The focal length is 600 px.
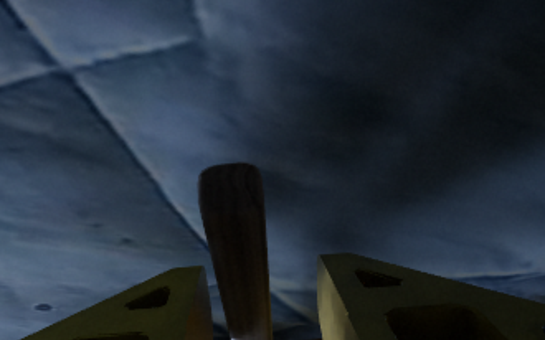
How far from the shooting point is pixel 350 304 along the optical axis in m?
0.07

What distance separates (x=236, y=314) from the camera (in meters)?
0.09

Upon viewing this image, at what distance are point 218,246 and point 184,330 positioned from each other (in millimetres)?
11

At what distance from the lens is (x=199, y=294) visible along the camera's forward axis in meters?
0.09

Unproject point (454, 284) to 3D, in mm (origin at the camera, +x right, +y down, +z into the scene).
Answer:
(23, 15, 78)

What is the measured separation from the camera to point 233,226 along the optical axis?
65 millimetres

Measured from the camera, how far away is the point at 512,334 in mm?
66

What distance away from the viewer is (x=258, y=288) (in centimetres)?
8.0

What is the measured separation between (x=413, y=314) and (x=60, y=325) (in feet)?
0.14

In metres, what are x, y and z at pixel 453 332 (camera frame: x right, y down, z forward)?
(0.022, 0.020, 0.076)

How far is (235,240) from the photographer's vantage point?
6.8 centimetres

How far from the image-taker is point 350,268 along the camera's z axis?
0.09m
